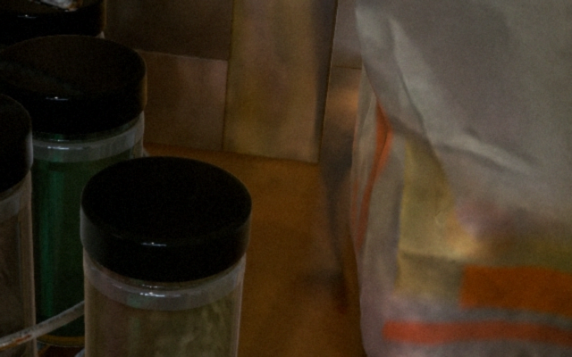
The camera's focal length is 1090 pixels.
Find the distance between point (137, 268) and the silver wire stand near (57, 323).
around 4.8cm
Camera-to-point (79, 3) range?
around 25.8cm
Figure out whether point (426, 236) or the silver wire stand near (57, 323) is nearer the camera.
the silver wire stand near (57, 323)
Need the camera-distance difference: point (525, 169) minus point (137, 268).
around 7.4cm
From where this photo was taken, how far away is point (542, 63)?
around 32.9cm
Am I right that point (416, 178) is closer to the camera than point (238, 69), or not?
yes
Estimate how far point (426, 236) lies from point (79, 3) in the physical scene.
around 15.0cm
